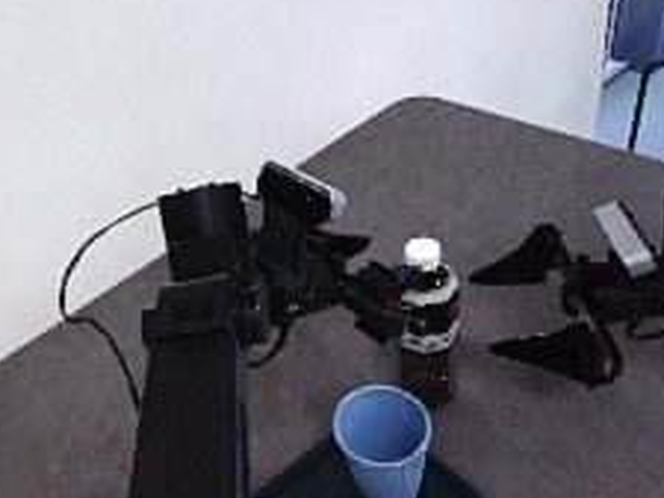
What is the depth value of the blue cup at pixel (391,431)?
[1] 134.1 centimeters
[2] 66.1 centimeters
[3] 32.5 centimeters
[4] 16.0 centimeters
2
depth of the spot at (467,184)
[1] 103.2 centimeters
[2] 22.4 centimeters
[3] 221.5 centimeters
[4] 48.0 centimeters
1
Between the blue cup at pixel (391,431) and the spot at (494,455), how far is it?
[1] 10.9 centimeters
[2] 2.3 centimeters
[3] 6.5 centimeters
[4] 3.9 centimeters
1
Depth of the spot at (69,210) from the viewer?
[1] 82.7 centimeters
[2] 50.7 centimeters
1
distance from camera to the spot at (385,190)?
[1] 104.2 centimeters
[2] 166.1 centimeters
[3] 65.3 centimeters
1
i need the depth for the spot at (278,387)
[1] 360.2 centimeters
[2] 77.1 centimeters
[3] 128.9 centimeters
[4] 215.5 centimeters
2
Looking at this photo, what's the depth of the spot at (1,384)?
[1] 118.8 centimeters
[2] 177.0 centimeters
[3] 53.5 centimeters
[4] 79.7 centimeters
4
